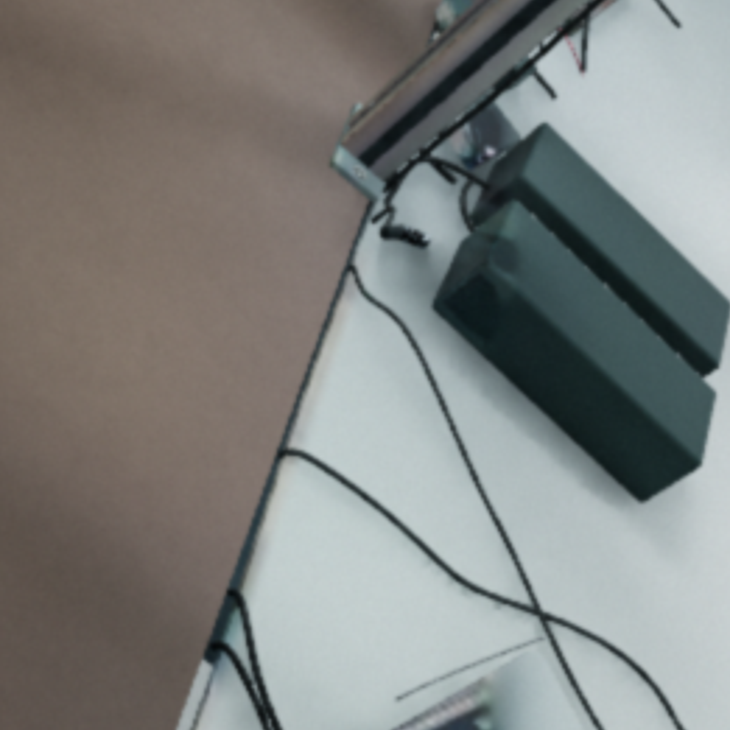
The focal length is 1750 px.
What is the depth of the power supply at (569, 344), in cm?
114.0
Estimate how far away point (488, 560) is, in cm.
103.7
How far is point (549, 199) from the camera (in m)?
1.204
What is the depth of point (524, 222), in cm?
116.5
